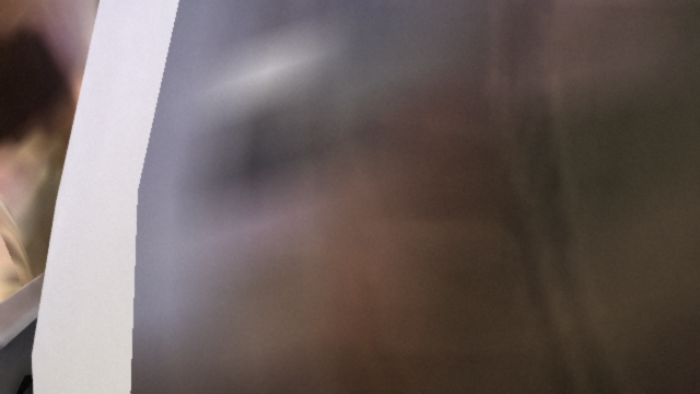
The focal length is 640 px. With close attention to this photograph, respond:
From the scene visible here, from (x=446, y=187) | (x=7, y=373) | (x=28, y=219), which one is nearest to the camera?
(x=446, y=187)

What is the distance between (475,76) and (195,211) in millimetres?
11

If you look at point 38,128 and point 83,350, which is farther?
point 38,128

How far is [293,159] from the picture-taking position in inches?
0.89

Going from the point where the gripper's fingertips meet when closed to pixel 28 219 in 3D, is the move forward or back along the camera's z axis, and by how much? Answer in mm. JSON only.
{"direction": "forward", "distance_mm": 23}

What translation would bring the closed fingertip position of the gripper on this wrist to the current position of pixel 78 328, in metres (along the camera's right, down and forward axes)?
(-0.008, -0.013, -0.041)

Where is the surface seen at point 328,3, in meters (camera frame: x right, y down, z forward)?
(-0.001, -0.007, 0.024)

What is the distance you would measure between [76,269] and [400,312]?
1.5 centimetres

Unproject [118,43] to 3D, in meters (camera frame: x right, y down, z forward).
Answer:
(-0.011, -0.007, 0.030)

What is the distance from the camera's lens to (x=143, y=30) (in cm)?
2.8

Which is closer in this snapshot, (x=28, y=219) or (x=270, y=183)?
(x=270, y=183)

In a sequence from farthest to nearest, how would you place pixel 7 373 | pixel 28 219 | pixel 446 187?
pixel 28 219
pixel 7 373
pixel 446 187

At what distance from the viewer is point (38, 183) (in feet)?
0.306

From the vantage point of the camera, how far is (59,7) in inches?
4.37

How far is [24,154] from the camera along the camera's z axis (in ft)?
0.303

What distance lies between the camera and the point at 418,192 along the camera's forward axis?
0.070 ft

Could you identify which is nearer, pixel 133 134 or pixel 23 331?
pixel 133 134

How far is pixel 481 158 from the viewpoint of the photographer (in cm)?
2.1

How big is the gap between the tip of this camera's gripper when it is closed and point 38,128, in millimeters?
59

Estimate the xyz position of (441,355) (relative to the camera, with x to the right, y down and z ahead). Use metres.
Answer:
(0.003, 0.005, 0.020)

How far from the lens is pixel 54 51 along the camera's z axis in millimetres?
104

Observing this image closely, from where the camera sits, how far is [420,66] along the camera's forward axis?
0.075 feet
